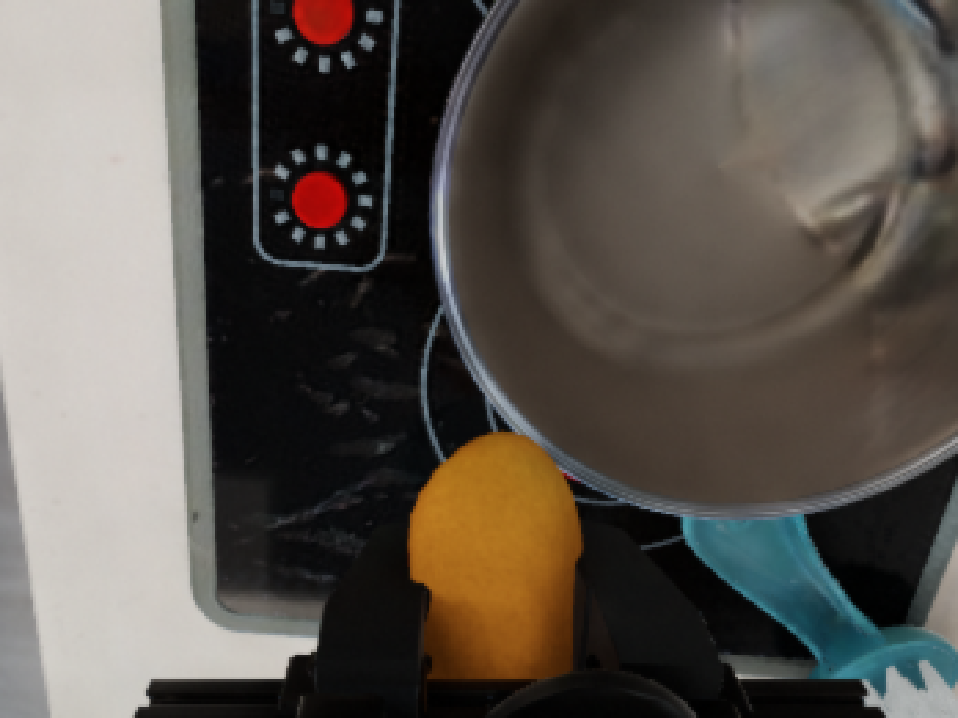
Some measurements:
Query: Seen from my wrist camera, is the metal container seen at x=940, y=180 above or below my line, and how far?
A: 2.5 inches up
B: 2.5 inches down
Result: A
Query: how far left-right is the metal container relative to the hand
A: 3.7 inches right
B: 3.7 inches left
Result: A
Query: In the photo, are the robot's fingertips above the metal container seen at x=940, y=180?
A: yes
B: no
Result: B
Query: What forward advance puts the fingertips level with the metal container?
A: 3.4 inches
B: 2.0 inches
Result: B
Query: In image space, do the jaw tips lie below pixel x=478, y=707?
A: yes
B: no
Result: B
